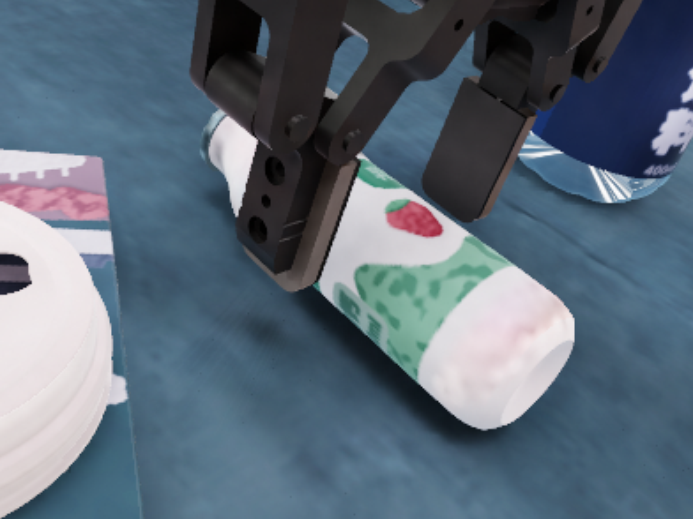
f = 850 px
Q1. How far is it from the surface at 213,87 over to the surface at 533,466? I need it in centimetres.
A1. Looks like 12.0 cm.

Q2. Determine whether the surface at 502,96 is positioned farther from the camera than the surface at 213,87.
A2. Yes

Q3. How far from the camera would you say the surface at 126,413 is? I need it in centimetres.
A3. Roughly 16.2 cm.

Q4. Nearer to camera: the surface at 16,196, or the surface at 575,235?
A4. The surface at 16,196, by the look of it.

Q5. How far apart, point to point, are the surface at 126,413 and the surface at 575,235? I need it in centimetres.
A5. I get 19.5 cm.

